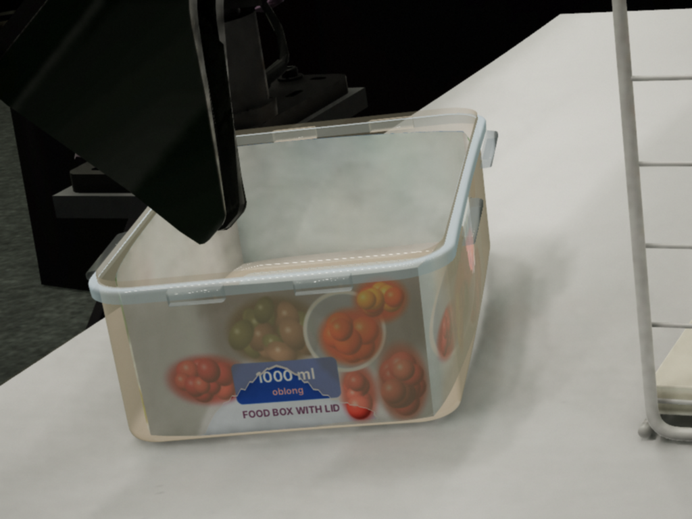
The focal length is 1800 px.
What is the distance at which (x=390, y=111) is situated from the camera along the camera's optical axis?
7.803ft

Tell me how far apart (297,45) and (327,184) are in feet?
5.554

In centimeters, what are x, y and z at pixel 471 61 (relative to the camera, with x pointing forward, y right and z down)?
(231.2, 16.1, -25.5)

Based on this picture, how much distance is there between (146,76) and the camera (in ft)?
1.752

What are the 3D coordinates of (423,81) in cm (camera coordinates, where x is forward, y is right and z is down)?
(235.4, 10.1, -23.3)

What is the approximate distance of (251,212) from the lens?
0.755 meters

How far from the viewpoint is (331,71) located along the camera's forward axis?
240.8cm

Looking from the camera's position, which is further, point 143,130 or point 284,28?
point 284,28

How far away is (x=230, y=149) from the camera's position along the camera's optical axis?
0.575 m

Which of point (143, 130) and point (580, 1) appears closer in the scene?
point (143, 130)

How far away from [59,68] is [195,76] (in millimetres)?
40

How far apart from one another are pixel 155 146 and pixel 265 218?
215 mm

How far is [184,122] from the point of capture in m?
0.542

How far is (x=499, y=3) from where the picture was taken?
226.1 centimetres

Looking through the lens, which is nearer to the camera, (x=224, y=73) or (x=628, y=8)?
(x=224, y=73)

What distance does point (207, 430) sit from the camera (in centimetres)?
59.2

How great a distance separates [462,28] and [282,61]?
4.234 ft
